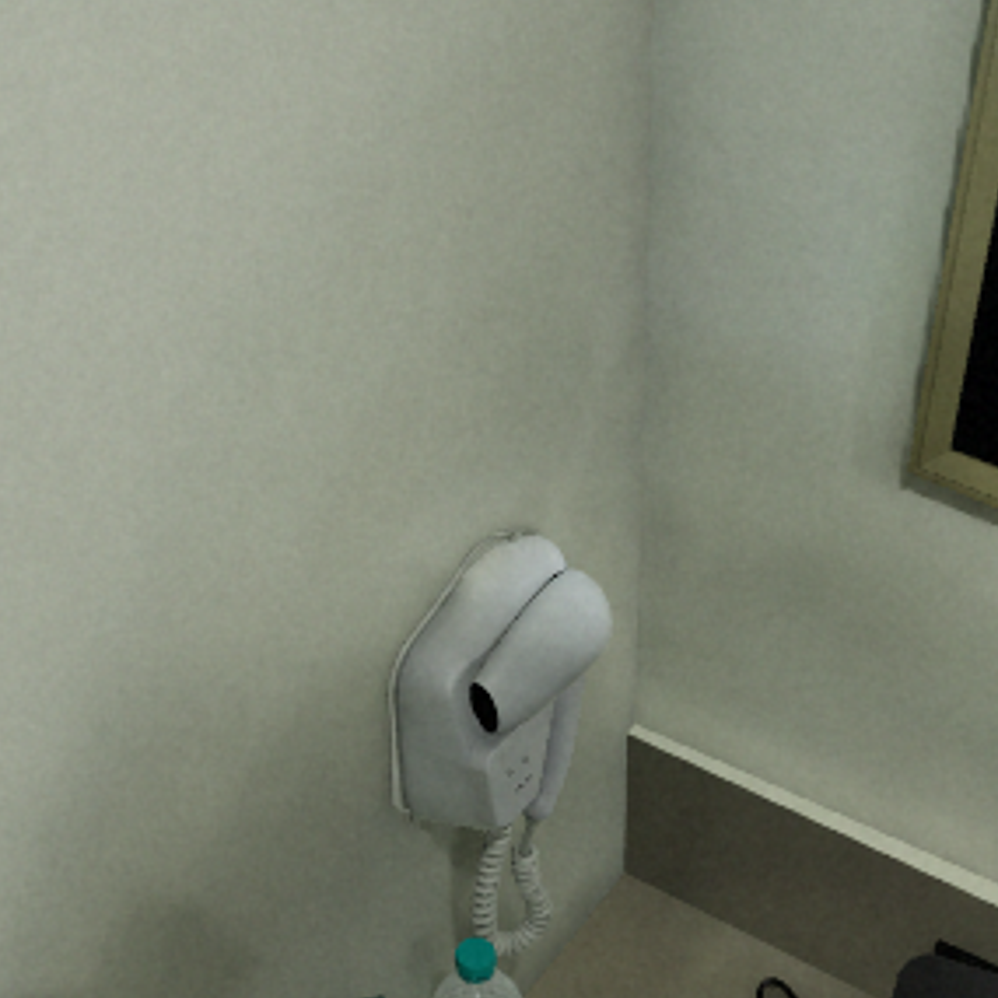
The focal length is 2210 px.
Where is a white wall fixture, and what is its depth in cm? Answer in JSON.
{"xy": [463, 758], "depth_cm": 157.2}
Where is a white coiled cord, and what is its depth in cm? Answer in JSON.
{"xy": [481, 898], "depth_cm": 172.2}
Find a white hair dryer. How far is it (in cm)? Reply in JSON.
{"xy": [523, 656], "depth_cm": 157.1}
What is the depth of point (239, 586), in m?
1.354
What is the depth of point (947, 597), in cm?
170.0
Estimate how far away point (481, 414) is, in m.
1.547
